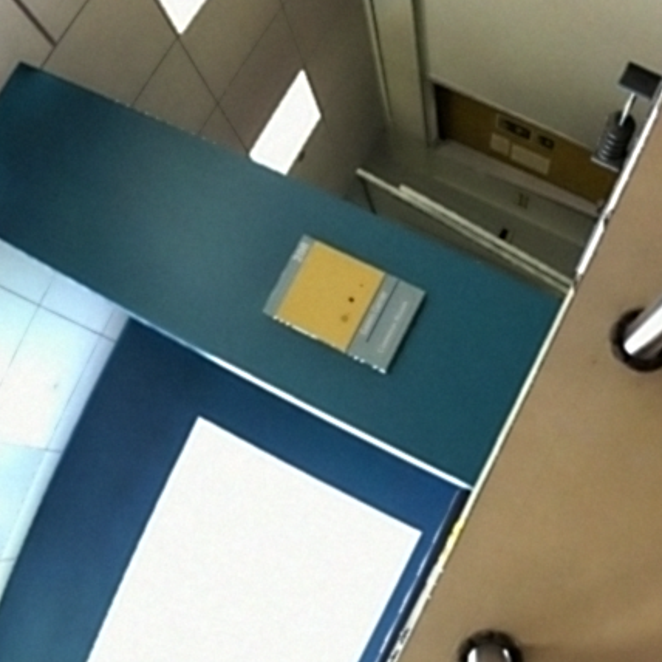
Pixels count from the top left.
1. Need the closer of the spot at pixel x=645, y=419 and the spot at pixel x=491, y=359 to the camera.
The spot at pixel x=645, y=419.
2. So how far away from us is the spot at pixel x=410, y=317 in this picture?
1.99 metres.
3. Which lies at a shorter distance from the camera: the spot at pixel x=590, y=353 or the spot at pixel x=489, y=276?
The spot at pixel x=590, y=353.
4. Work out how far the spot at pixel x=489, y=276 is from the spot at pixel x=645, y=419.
1.71 metres.
